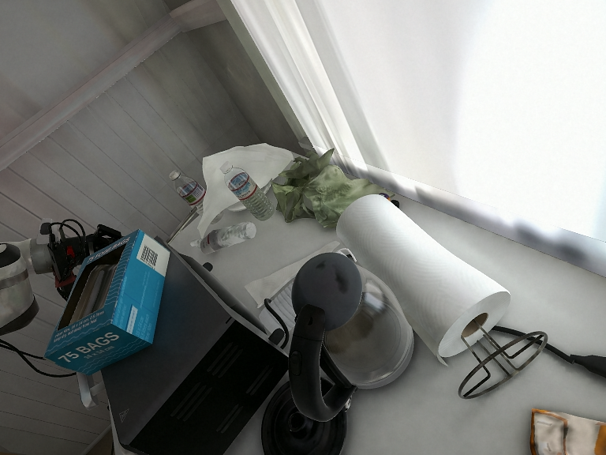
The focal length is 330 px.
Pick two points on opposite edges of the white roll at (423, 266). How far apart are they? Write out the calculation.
Real size: about 28.6 cm
Edges: (365, 196), (482, 336)
Apparent size = sqrt((482 - 365)^2 + (336 - 196)^2) = 182 px
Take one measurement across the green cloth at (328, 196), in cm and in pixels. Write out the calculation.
Real size: about 25.6 cm
Edges: (279, 211), (374, 184)
Apparent size = sqrt((374 - 279)^2 + (211 - 184)^2) = 99 px
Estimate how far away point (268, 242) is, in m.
0.842
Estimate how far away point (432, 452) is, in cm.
42.0
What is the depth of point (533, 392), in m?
0.410
